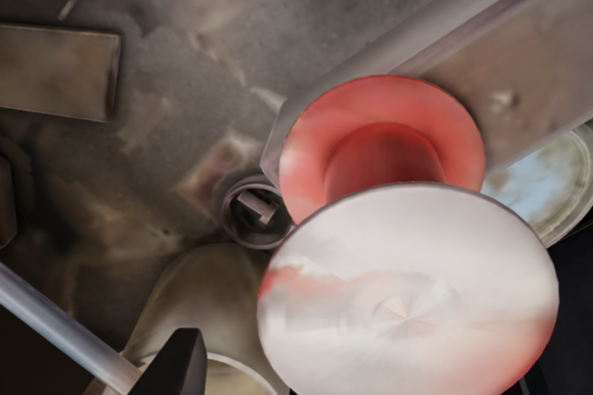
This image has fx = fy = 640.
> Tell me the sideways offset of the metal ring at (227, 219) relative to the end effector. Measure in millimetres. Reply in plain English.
Seen from the wrist camera, the metal ring at (227, 219) is offset from the fingertips by 66 mm to the left.
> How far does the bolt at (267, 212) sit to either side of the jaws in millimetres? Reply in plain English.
Lining my fingers up with the bolt at (267, 212) takes a sideways move of 47 mm to the left.
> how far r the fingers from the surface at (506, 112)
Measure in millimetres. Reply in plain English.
The gap from the gripper tips to the surface at (506, 112) is around 80 mm.
